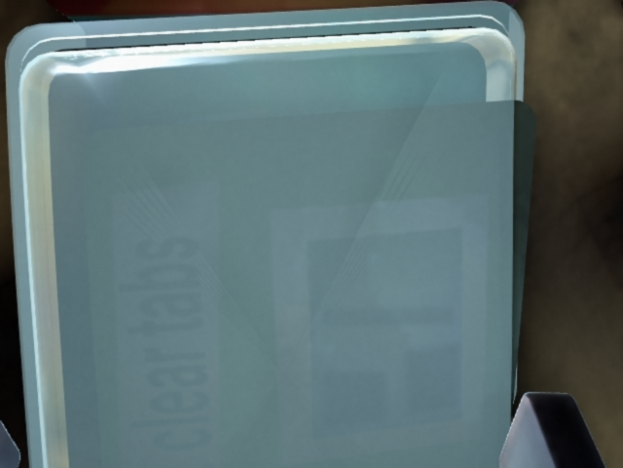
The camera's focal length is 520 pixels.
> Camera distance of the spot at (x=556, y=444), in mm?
73 millimeters
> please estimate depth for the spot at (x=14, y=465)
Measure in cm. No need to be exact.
9 centimeters
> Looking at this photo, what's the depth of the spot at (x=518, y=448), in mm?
83 millimeters
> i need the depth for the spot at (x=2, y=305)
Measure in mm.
113 millimeters
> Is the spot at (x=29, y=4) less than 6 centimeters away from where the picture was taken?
No
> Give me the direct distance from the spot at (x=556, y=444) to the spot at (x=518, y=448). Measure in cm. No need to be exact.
1 centimeter
